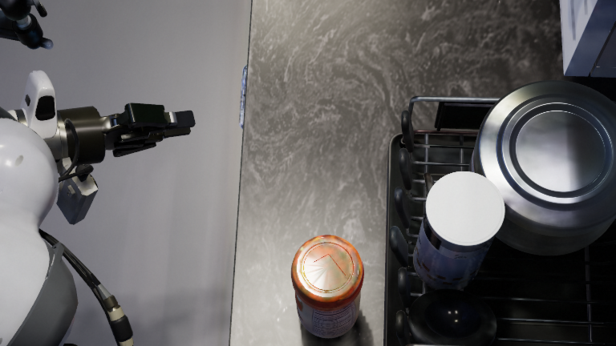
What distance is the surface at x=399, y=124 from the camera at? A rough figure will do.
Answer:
4 feet
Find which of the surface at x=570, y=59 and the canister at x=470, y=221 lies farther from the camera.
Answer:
The canister at x=470, y=221
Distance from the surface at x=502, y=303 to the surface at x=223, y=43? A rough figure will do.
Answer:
4 feet
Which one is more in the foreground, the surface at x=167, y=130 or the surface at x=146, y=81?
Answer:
The surface at x=167, y=130
